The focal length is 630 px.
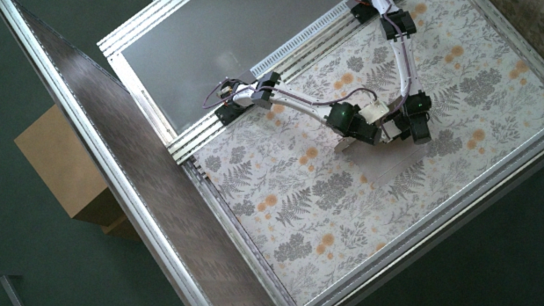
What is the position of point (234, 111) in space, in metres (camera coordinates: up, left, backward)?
(0.150, 0.136, -2.268)

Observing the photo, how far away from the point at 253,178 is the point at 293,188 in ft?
0.48

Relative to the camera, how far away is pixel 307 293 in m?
2.10

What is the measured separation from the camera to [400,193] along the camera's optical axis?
211.9 cm

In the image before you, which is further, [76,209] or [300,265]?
[76,209]

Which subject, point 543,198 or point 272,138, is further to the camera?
point 543,198

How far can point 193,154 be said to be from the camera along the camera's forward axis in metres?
2.27

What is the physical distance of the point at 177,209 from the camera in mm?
1742

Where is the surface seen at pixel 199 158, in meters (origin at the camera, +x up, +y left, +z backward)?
(-0.020, 0.258, -2.264)

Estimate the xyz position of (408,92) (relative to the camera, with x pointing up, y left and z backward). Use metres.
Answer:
(0.181, -0.410, -1.899)

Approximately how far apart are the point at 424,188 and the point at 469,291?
2.885ft

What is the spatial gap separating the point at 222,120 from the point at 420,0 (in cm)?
82.4

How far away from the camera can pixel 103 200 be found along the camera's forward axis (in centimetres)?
238.0

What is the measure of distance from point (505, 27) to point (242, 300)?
1334mm

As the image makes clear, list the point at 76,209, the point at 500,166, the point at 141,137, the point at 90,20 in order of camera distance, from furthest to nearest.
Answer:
the point at 90,20 → the point at 76,209 → the point at 141,137 → the point at 500,166

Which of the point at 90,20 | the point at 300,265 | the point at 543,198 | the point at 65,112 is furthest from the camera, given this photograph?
the point at 90,20

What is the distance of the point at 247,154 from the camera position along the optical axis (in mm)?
2238

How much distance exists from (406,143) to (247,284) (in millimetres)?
717

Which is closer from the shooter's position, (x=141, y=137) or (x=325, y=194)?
(x=141, y=137)

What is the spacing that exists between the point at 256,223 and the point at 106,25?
5.508 feet

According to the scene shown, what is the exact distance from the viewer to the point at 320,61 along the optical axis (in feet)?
7.43

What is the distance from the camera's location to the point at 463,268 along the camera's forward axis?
9.109 feet

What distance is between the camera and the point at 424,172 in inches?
83.48
